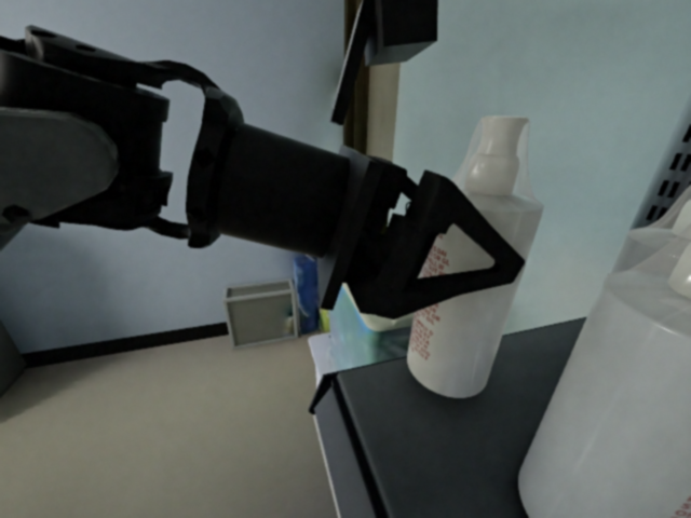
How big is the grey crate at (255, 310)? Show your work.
Actual size ≈ 42.9 cm
Edge pixels: (225, 318), (295, 308)
Size in the image = √((295 - 225)² + (318 - 308)²) = 71 px
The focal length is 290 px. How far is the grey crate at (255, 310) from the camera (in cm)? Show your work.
Depth = focal length × actual size / size in the image = 290 × 42.9 / 71 = 175.2 cm
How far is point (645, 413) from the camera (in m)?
0.099
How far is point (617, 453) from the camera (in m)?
0.109
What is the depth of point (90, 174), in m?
0.106
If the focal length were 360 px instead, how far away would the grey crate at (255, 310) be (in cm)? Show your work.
Depth = focal length × actual size / size in the image = 360 × 42.9 / 71 = 217.5 cm
